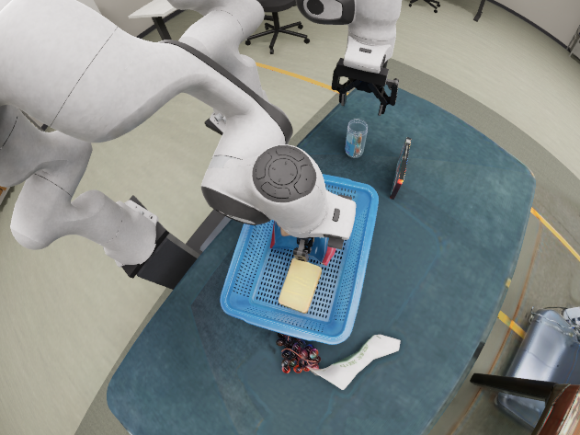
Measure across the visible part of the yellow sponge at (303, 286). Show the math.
Real size: about 7.0 cm
Opposite edges: (285, 280), (315, 291)
Size in the image = sqrt((315 - 285)^2 + (291 - 280)^2) = 32 px
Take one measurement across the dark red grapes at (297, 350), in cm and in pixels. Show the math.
Real size: about 7.3 cm
Opposite edges: (281, 355), (314, 347)
Size in the image = sqrt((314 - 281)^2 + (355 - 347)^2) = 34 px
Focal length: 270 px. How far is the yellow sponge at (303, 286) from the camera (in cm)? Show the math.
Distance = focal length * real size / size in the image = 270 * 7.0 / 32 = 59.1 cm
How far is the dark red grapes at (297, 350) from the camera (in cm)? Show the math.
Distance = focal length * real size / size in the image = 270 * 7.3 / 34 = 58.0 cm
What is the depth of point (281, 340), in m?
0.556
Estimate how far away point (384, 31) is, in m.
0.333
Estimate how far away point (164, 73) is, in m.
0.191
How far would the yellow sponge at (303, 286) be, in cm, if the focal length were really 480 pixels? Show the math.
Distance = focal length * real size / size in the image = 480 * 7.0 / 32 = 105.0 cm
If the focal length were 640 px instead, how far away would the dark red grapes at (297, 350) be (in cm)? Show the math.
Distance = focal length * real size / size in the image = 640 * 7.3 / 34 = 137.4 cm
